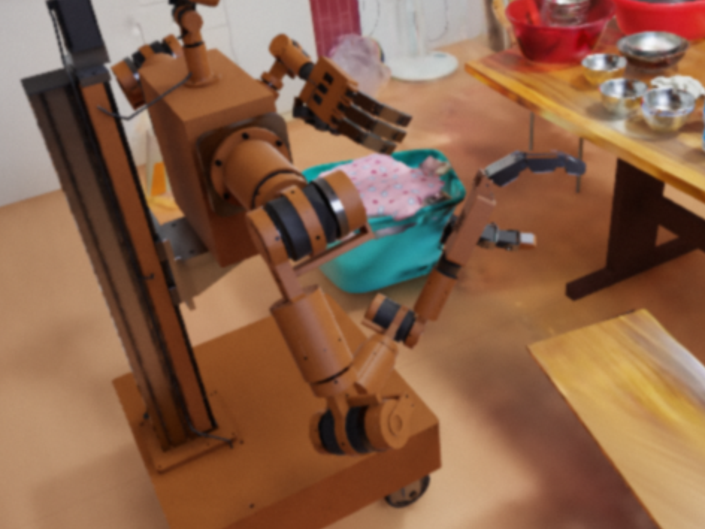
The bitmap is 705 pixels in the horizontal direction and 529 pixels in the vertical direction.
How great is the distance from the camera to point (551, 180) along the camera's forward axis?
3.133 metres

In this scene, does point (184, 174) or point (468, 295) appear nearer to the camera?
point (184, 174)

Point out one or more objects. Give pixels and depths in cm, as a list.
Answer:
- steel bowl (605, 67): 209.8 cm

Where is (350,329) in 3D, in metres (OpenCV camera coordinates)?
(-0.006, 0.170, 2.011)

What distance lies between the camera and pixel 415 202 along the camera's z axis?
7.643 ft

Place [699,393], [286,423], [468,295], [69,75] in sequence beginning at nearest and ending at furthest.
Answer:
[69,75], [699,393], [286,423], [468,295]

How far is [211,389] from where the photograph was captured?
74.18 inches

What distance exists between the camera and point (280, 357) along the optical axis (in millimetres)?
1951

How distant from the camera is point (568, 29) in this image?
209.9 centimetres

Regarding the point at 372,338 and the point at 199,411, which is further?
the point at 199,411

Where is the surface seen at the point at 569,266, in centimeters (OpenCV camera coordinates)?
(74.8, 0.8, 265.2)

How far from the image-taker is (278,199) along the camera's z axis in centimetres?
111.3

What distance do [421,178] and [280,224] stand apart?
1390mm

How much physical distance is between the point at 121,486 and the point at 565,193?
6.431ft

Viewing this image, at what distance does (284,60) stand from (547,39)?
0.748 meters

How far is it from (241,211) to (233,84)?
22.5cm

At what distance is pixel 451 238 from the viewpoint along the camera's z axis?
1.382m

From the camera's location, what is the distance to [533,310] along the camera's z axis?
2.486 metres
